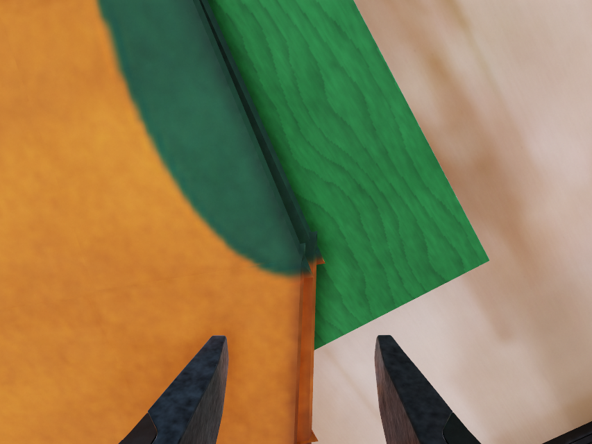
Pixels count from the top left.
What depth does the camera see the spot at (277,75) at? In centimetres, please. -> Depth: 14.2 centimetres.
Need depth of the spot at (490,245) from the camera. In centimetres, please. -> Approximately 25.0 centimetres.
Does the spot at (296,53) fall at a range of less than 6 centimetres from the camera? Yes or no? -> no
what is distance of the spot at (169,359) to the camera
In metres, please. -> The depth is 0.169 metres.
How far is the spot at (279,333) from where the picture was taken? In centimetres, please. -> 16.4 centimetres from the camera.
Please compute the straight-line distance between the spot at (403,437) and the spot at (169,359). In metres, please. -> Approximately 0.086 metres.
